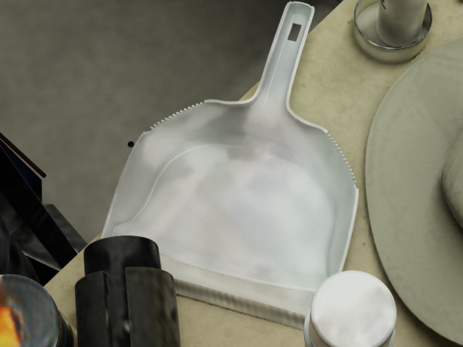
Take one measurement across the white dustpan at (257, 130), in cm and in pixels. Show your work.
Real size ~ 34.0 cm
Edge pixels: (206, 302), (297, 1)
Size in pixels = sqrt((297 - 206)**2 + (302 - 1)**2) = 314 px
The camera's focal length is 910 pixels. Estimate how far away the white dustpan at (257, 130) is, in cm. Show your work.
Depth = focal length * real size / size in pixels = 910 * 34.0 / 314 = 98.5 cm
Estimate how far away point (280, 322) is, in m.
0.906
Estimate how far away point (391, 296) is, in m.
0.648
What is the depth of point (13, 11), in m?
2.145
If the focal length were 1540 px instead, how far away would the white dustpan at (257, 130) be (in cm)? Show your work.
Depth = focal length * real size / size in pixels = 1540 * 34.0 / 314 = 166.8 cm
